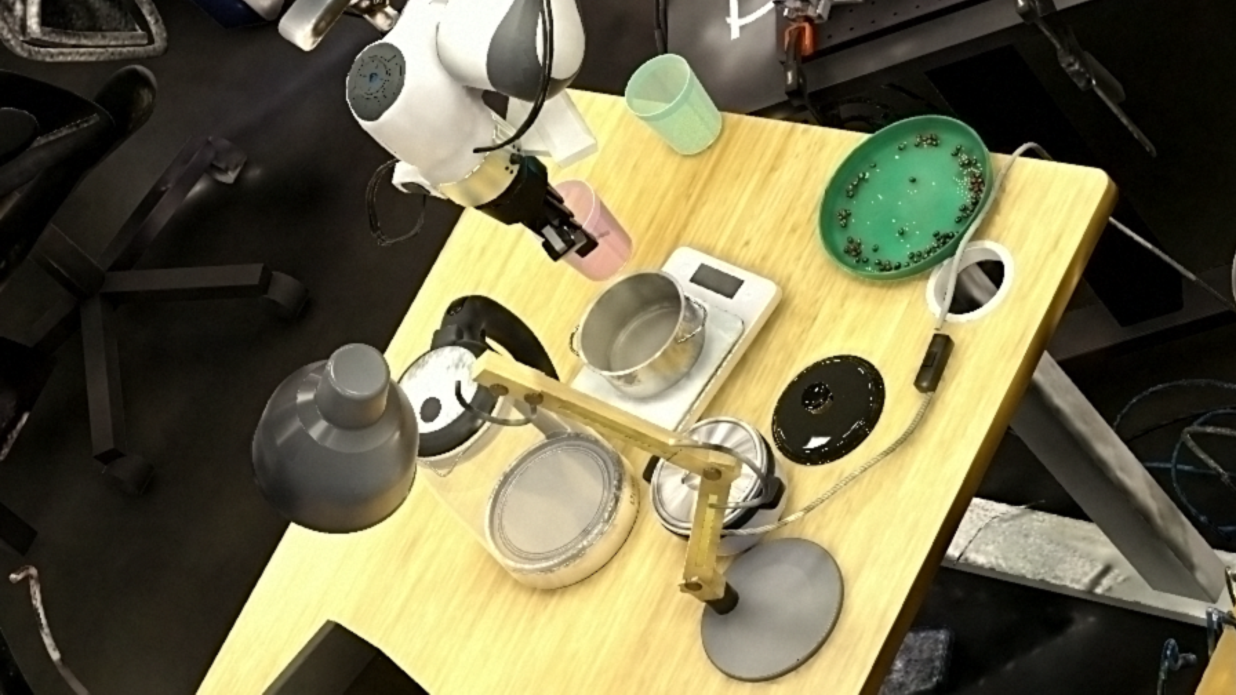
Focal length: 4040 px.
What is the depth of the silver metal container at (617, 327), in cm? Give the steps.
Real size ~ 11.4 cm
Edge pixels: (602, 376), (683, 291)
Size in the image = sqrt((683 - 602)**2 + (376 - 291)**2) = 117 px
Distance = focal length * real size / size in the image = 4040 * 11.4 / 117 = 393.6 cm
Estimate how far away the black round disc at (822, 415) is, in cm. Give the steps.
Real size ~ 12.0 cm
Edge pixels: (783, 455), (873, 365)
Size in the image = sqrt((873 - 783)**2 + (455 - 365)**2) = 127 px
Distance = focal length * real size / size in the image = 4040 * 12.0 / 127 = 381.7 cm
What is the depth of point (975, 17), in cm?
411.9
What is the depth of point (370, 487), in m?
3.47
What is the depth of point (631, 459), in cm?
391.9
